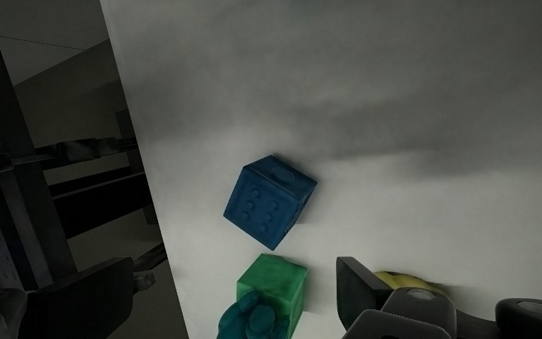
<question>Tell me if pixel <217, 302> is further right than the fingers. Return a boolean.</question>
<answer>False</answer>
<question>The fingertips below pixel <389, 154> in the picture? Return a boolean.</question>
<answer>True.</answer>
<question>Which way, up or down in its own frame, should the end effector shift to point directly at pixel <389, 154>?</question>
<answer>Up.</answer>
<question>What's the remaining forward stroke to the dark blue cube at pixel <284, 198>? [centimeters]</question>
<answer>~9.2 cm.</answer>
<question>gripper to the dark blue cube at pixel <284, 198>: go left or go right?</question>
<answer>Right.</answer>
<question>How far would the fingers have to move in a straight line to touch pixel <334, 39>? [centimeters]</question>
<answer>~19.2 cm.</answer>
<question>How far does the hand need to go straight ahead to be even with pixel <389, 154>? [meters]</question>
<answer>~0.100 m.</answer>
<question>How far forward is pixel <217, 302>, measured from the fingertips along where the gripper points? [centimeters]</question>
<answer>~24.2 cm.</answer>
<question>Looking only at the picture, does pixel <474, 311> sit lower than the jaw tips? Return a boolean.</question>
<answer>True.</answer>
